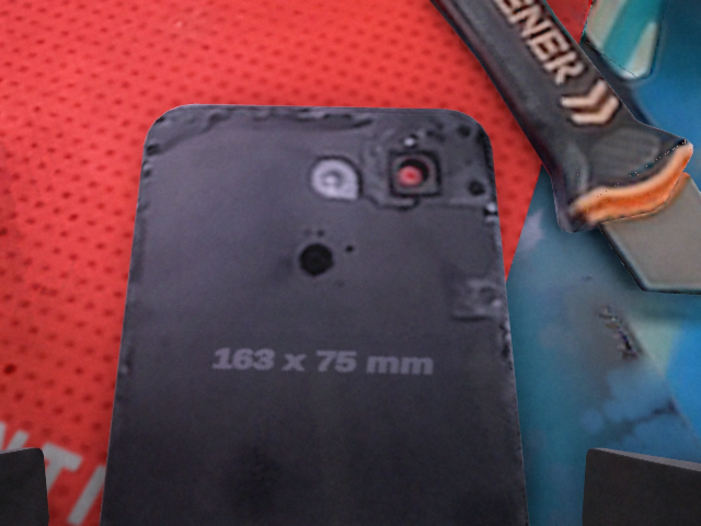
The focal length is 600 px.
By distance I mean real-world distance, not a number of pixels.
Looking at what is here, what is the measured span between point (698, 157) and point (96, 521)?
14.2cm

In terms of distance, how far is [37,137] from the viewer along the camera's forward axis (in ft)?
0.43

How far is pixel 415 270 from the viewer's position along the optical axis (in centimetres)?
11.6

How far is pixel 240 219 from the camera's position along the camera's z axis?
11.8 cm

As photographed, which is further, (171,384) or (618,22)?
(618,22)

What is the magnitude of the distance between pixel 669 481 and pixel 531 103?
0.253 feet

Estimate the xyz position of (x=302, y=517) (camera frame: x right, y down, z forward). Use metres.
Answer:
(-0.008, 0.043, 0.102)

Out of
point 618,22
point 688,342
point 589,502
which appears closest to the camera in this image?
point 589,502

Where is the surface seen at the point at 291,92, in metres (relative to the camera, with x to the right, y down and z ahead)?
(-0.013, -0.038, 0.134)

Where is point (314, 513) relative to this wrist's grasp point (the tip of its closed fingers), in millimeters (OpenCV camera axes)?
(0, 6, 2)

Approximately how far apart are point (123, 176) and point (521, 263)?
0.281ft

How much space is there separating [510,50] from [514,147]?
0.02 metres

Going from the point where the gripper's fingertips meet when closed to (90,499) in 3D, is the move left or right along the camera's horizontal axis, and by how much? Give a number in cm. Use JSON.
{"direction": "left", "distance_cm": 4.1}

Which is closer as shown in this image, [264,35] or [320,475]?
[320,475]

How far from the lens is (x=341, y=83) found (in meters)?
0.13

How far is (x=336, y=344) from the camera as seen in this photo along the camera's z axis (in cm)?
11.1

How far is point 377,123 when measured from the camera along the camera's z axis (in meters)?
0.13

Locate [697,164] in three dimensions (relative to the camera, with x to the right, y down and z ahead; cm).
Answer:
(7.6, -2.1, 13.1)

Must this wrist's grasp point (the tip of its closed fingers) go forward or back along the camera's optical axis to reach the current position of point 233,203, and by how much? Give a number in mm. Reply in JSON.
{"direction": "forward", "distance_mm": 20}

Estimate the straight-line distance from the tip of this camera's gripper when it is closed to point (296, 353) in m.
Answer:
0.02

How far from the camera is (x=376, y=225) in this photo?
0.12m

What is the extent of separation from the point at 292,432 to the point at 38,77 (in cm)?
9.8

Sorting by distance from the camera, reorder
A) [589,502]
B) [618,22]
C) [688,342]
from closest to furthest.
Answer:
[589,502]
[688,342]
[618,22]

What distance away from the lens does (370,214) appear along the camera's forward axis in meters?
0.12

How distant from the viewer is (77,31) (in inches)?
5.46

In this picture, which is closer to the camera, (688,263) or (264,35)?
(688,263)

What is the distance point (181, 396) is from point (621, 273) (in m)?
0.09
